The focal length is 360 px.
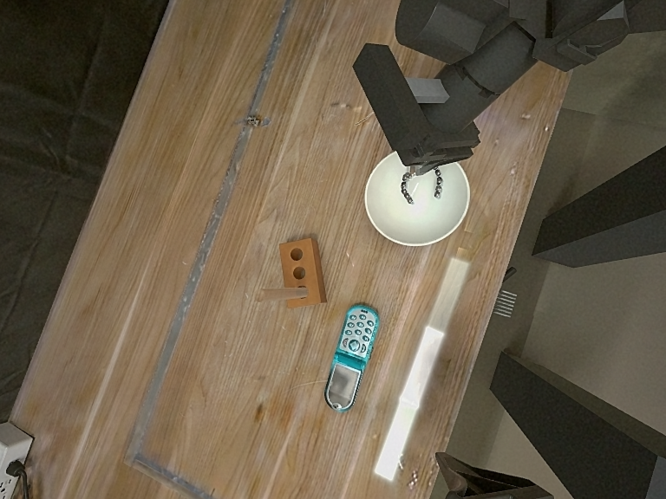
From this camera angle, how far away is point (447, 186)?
0.518 metres

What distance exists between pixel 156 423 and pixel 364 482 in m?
0.356

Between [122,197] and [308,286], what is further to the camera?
[122,197]

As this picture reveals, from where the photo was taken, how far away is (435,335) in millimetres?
523

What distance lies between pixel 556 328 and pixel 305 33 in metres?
1.229

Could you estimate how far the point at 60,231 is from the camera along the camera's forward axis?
0.655 metres

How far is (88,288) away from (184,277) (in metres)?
0.204

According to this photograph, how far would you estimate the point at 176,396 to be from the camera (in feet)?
1.982

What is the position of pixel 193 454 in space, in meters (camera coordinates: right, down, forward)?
(-0.226, 0.333, 0.584)

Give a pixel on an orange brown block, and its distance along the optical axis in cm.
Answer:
(309, 259), 54.1 cm

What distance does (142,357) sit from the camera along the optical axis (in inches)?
24.71

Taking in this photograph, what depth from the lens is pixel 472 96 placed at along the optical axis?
31.8 centimetres

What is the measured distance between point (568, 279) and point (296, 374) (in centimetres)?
113.7

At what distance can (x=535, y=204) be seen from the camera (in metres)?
1.323

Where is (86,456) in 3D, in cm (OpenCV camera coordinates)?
(-43.1, 36.1, 62.9)

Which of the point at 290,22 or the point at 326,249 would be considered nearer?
the point at 326,249

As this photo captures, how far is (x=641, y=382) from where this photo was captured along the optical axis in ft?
3.880

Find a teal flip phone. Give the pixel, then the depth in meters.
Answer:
(349, 384), 0.525 meters

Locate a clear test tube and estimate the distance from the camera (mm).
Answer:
(297, 292), 511 mm

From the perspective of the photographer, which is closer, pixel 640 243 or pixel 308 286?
pixel 308 286
